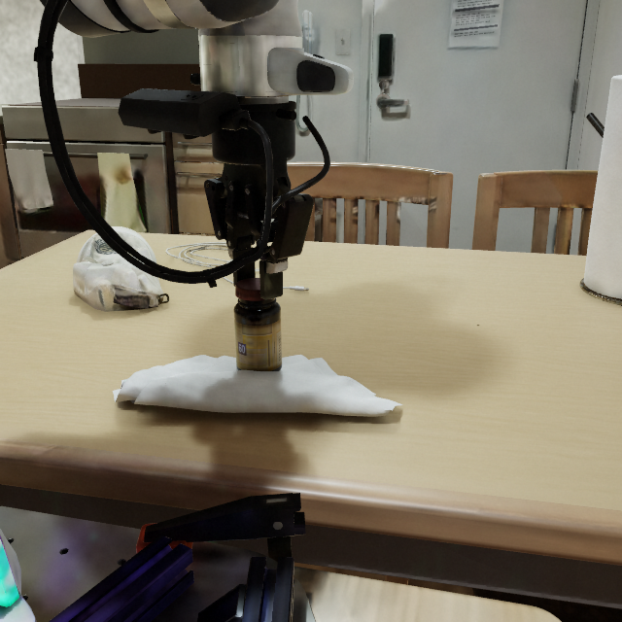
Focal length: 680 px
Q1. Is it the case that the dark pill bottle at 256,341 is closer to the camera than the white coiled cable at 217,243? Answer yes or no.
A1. yes

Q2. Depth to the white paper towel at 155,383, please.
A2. ~62.1 centimetres

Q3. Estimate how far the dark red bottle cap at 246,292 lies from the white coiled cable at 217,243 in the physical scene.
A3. ~55.7 centimetres

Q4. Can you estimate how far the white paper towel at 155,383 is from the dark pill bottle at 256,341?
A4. ~10.2 centimetres

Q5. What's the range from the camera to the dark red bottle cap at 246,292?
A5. ~64.1 centimetres

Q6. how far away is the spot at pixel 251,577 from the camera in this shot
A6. ~37.2 centimetres

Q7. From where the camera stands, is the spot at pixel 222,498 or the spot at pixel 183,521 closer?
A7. the spot at pixel 183,521

